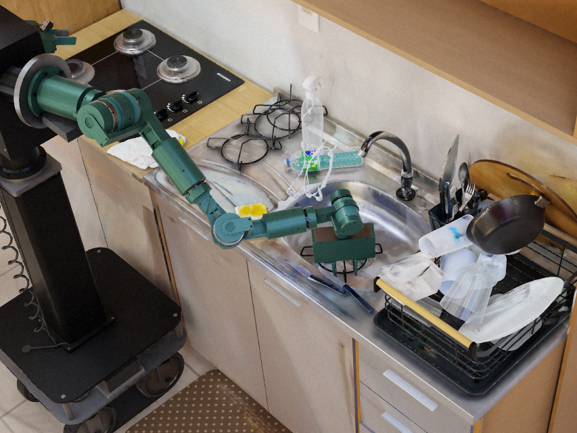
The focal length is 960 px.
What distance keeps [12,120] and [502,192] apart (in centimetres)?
115.2

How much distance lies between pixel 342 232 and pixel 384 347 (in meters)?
0.284

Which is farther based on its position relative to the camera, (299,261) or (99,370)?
(99,370)

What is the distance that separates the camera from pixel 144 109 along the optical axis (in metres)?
2.088

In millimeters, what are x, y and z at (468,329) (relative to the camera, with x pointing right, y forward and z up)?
(403, 2157, -252)

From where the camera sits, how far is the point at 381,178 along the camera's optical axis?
2.626 meters

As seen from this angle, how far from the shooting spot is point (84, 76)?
3.044m

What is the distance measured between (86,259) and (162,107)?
20.55 inches

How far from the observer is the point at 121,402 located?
10.355 feet

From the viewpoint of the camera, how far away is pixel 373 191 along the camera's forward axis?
260.9 cm

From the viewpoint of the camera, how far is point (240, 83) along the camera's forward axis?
2.982 meters

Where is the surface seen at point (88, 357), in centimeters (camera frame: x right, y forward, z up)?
(-58.9, 284.2, -41.5)

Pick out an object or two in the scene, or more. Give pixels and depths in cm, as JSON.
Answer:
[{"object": "black dish drying rack", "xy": [547, 231], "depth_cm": 223.6}, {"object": "black frying pan", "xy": [496, 235], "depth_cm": 212.5}, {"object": "whitish container", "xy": [427, 277], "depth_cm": 212.8}, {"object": "clear cups", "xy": [466, 296], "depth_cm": 211.3}]

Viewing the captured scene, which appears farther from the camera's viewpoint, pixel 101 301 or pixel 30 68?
pixel 101 301

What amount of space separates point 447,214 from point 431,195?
230 millimetres

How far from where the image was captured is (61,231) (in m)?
2.618

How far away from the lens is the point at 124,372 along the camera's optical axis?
2.853 metres

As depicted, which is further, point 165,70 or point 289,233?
point 165,70
